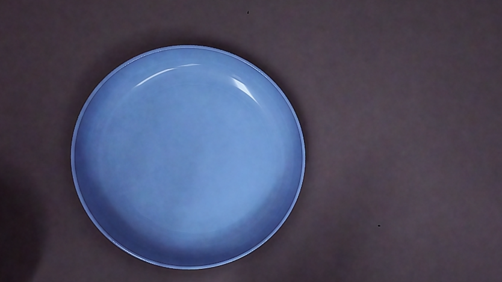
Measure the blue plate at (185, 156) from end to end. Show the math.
Actual size ≈ 20.1 cm
Opposite edges: (71, 157), (305, 157)
Size in the image = 305 - 71 = 234 px
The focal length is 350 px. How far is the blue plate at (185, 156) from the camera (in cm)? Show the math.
Depth = focal length × actual size / size in the image = 350 × 20.1 / 234 = 30.1 cm
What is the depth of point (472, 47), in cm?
42.3
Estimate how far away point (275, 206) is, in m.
0.34
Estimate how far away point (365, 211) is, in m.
0.37
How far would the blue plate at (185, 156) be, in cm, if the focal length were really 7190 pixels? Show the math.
Depth = focal length × actual size / size in the image = 7190 × 20.1 / 234 = 617.6 cm
